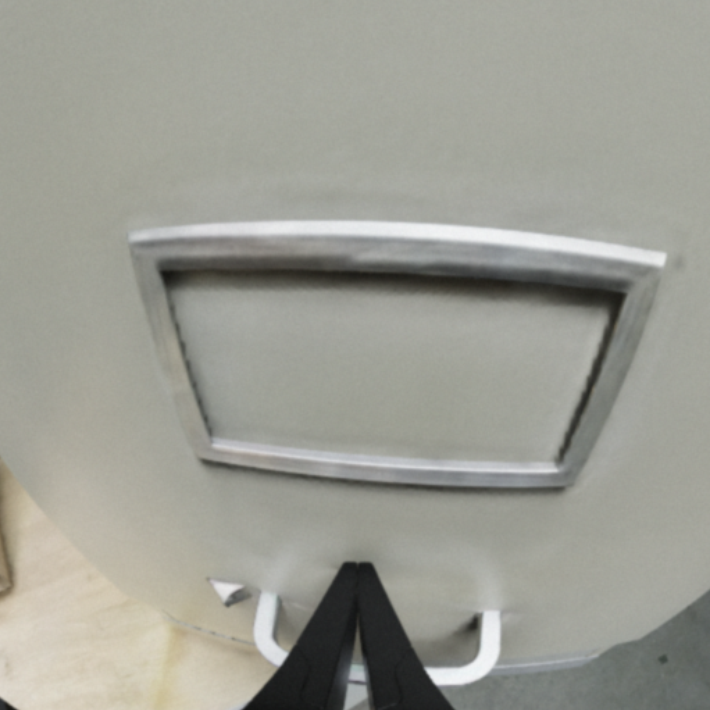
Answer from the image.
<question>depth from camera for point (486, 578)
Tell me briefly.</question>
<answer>11 cm or so.</answer>
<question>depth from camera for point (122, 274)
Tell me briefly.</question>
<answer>6 cm or so.</answer>
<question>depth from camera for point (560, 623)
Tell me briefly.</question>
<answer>13 cm or so.</answer>
